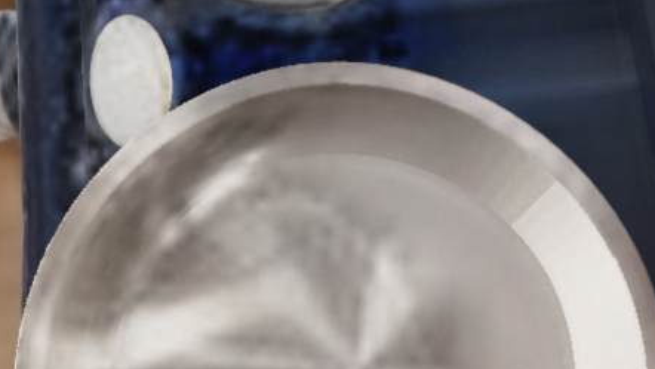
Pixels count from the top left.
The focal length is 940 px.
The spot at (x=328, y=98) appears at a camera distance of 6 inches.
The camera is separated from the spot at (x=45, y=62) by 7 inches.
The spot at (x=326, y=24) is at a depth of 8 inches.
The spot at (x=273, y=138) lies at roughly 6 inches from the camera.
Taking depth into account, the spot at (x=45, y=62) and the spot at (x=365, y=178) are 3 inches apart.
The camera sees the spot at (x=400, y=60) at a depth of 7 inches.
